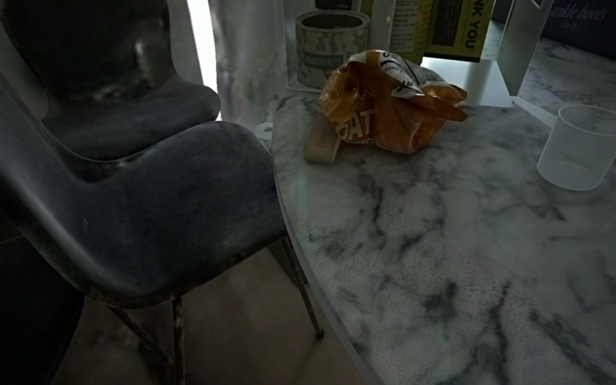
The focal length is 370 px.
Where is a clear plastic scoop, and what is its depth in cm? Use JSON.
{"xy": [584, 161], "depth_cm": 26.6}
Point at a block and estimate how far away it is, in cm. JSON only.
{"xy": [320, 144], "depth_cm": 31.1}
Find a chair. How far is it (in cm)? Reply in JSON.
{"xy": [185, 188], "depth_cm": 80.0}
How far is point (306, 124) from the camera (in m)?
0.370
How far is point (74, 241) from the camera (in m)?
0.558
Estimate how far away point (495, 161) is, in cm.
31.5
